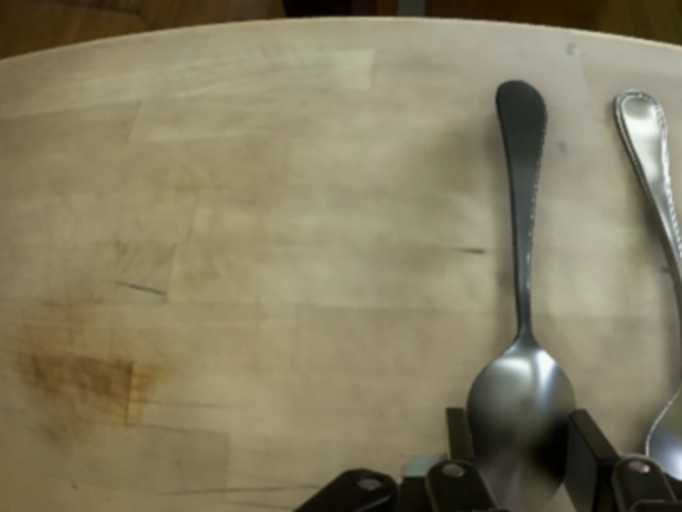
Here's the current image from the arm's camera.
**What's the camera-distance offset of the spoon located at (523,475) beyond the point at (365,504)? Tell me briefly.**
Around 0.039 meters, I think.

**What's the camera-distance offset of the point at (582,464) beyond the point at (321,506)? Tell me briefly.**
Around 0.029 meters, I think.

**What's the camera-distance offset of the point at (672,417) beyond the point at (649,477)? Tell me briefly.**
Around 0.059 meters, I think.

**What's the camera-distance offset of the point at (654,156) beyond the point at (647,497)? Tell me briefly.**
Around 0.107 meters, I think.

